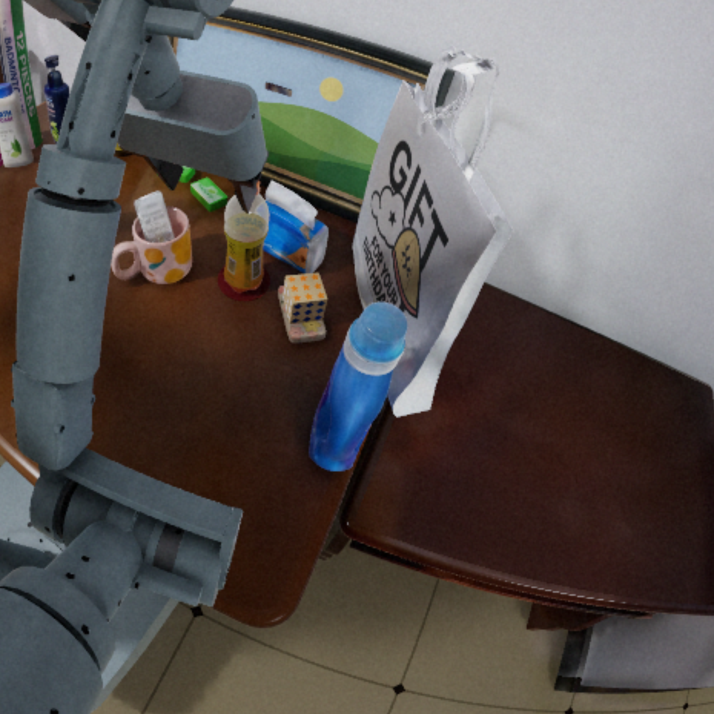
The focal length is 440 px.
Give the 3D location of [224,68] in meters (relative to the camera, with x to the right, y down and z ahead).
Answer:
(-0.274, -0.560, 0.709)

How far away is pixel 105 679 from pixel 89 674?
2.776 feet

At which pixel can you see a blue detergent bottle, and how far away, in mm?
(343,419), 478 mm

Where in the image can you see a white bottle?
(6, 120)

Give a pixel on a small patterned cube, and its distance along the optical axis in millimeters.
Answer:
[298,292], 649 millimeters

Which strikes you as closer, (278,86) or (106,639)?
(106,639)

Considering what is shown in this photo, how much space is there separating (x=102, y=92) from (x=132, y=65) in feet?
0.070

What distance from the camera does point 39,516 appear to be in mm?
234

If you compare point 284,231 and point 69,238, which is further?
point 284,231

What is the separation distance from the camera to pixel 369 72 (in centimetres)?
64.8

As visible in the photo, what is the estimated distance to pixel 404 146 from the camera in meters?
0.552

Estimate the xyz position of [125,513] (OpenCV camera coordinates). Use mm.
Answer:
(-147, 107, 246)

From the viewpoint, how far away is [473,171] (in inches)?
17.29

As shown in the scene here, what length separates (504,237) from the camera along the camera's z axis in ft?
1.325

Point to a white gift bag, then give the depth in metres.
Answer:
(399, 252), 0.605 metres

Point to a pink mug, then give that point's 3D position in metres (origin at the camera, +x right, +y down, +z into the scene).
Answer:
(163, 258), at (-0.307, -0.144, 0.634)

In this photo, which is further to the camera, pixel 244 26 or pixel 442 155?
pixel 244 26

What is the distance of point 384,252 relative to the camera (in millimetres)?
654

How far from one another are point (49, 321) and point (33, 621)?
143 millimetres

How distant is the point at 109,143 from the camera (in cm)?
17.1

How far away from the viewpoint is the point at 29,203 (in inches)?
6.37

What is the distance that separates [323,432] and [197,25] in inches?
18.92
